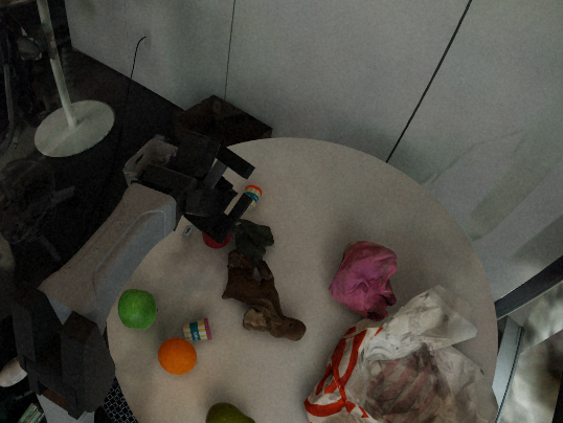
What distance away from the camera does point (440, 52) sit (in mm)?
1029

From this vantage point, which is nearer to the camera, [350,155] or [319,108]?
[350,155]

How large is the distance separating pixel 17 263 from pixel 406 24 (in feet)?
6.458

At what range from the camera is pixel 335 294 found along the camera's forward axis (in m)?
0.652

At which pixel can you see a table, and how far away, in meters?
(84, 132), 1.827 meters

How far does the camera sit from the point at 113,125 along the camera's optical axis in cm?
194.2

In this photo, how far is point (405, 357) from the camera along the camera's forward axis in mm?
638

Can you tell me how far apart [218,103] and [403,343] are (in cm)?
171.4

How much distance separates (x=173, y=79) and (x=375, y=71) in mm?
1395

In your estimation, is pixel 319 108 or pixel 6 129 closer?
pixel 6 129

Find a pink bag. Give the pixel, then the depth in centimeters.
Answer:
(372, 293), 67.0 centimeters

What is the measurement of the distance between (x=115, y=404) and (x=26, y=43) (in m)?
1.404

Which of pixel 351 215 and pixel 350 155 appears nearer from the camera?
pixel 351 215

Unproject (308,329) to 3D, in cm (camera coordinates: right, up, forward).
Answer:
(5.7, -24.7, 65.1)

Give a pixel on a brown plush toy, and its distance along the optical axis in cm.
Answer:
[270,308], 60.3 cm

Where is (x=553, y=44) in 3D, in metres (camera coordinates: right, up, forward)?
(0.935, 0.574, 0.733)

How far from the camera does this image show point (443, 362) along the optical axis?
2.026ft

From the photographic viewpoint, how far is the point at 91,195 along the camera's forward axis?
159.7 centimetres

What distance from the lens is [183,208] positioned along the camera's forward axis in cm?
40.1

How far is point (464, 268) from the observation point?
0.831 metres
